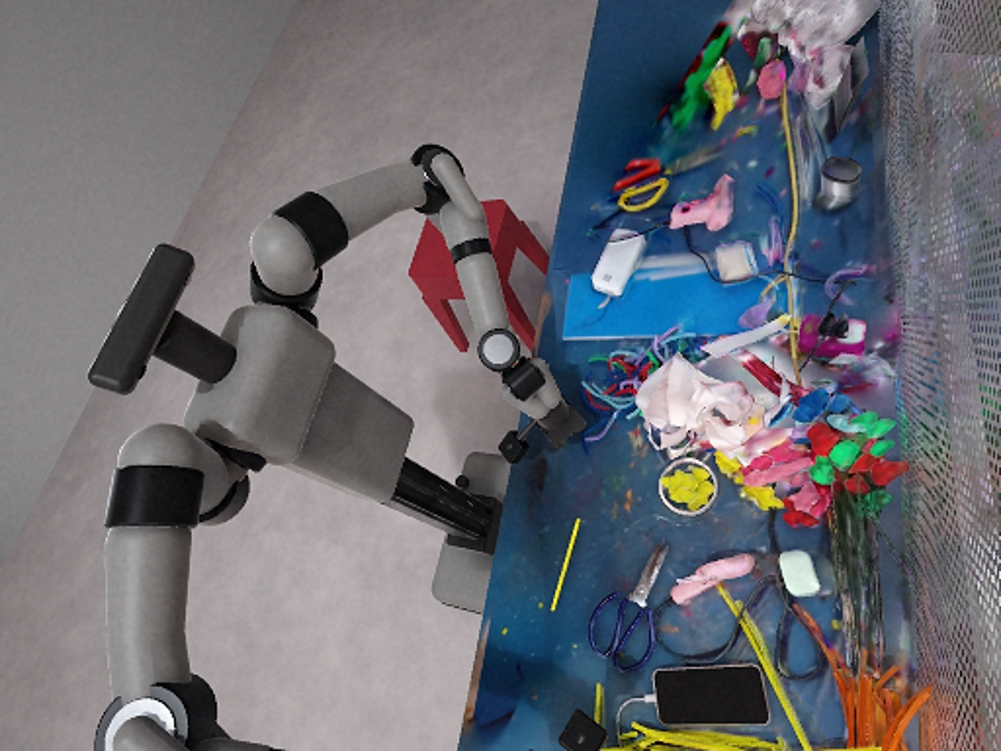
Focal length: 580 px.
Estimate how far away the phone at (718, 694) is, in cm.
77.0
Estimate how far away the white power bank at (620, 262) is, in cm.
114.5
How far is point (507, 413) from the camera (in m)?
2.119
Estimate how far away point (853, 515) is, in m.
0.812
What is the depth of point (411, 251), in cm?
267.8
